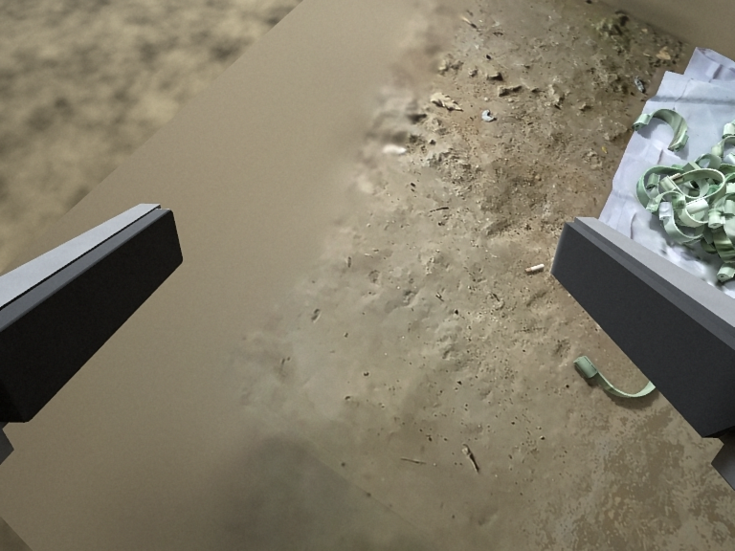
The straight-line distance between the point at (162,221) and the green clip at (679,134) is 111.4 cm.
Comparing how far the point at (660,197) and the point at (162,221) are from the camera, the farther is the point at (660,197).
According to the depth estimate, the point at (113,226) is 6.8 cm from the camera.
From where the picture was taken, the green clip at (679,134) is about 85.2 cm away.
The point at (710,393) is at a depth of 4.6 cm.
